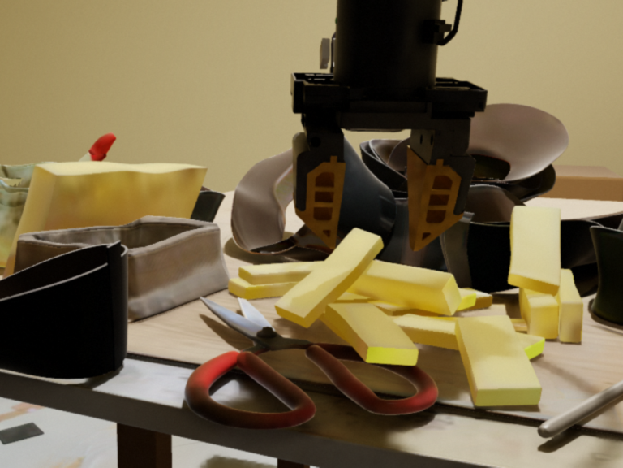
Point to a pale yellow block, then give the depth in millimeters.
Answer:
(543, 265), 542 millimeters

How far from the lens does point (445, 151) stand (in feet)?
1.43

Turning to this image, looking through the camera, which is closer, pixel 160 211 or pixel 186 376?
pixel 186 376

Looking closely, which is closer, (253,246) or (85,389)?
(85,389)

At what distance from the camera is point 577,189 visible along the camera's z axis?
2.31 m

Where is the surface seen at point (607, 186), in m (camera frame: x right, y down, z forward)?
(0.832, -0.134, 2.294)

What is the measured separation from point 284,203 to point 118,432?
0.984ft

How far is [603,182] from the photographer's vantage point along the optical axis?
2294 millimetres

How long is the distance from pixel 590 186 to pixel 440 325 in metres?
1.95

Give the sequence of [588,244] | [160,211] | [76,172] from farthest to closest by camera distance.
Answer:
[160,211] → [588,244] → [76,172]

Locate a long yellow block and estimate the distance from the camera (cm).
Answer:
(375, 341), 43.2 cm

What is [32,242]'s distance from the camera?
1.797 feet

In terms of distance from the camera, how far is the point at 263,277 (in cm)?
59.5

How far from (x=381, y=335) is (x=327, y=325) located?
0.08m

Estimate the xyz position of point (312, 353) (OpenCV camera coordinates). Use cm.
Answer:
(0.1, 6.6, 44.4)

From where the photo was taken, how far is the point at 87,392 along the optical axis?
1.359 ft

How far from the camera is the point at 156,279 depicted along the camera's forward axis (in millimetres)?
551

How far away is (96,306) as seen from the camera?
0.41m

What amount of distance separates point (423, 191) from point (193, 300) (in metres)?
0.21

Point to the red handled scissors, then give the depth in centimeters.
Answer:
(250,420), 35.2 centimeters
